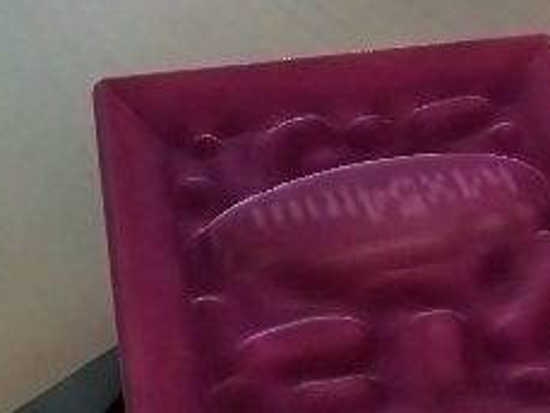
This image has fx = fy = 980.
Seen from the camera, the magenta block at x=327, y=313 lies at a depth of 0.089m.
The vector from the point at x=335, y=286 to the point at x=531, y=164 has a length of 0.027m.
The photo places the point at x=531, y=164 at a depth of 0.104m.
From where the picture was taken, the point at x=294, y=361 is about 0.085m away.
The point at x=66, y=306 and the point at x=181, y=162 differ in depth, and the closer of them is the point at x=181, y=162.
